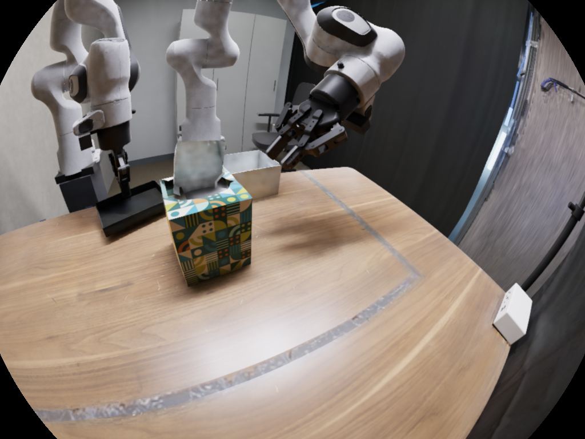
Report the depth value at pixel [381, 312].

Approx. 12.2 in.

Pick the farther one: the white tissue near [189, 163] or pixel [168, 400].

The white tissue near [189, 163].

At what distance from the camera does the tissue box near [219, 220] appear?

Approx. 10.6 in.

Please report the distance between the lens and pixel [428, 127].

Approx. 55.4 in.

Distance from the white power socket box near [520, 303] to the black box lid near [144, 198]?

Approx. 34.4 in.

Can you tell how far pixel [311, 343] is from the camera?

Approx. 10.2 in.

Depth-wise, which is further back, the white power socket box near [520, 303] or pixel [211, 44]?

Pixel [211, 44].

